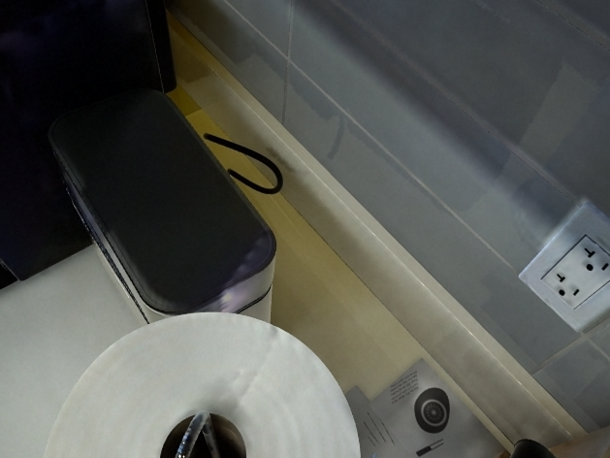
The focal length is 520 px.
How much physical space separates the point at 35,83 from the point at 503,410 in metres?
0.556

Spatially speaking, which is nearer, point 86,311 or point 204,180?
point 204,180

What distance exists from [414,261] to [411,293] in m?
0.039

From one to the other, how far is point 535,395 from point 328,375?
0.326 m

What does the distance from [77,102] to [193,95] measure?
323 millimetres

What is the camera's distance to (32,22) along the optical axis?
0.416 meters

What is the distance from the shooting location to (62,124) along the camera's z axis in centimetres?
48.1

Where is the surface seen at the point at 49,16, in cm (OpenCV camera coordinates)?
(-20.0, -16.7, 42.1)

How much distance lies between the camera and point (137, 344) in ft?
0.879

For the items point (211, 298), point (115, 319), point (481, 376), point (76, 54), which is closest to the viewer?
point (211, 298)

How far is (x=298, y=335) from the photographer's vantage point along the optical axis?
617mm

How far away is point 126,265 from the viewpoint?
1.334 ft

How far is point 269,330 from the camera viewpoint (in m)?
0.278

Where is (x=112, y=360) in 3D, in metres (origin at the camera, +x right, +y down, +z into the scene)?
(-0.096, 0.066, 0.263)

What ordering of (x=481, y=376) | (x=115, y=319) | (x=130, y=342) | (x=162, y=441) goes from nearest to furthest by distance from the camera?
(x=162, y=441), (x=130, y=342), (x=481, y=376), (x=115, y=319)

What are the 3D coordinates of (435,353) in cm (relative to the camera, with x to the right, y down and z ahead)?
(15.6, 14.8, 60.5)

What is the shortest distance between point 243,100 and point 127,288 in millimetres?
322

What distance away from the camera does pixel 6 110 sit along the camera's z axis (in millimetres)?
454

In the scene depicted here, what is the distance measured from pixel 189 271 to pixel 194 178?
93 millimetres

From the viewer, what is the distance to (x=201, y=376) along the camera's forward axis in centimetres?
26.1

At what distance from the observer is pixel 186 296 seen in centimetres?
39.8

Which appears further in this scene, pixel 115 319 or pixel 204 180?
pixel 115 319

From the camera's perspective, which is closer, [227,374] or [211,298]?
[227,374]
